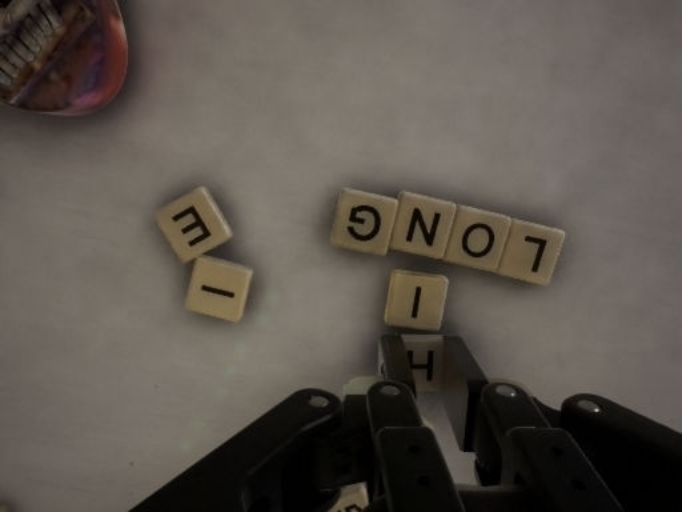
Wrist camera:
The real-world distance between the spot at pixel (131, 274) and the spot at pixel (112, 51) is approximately 7.1 centimeters.
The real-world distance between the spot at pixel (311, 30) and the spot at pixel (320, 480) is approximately 12.9 centimeters.
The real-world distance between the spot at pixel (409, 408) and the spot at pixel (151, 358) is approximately 10.2 centimeters.
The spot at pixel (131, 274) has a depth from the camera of 16.3 centimeters.
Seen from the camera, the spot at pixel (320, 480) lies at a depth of 11.3 centimeters.
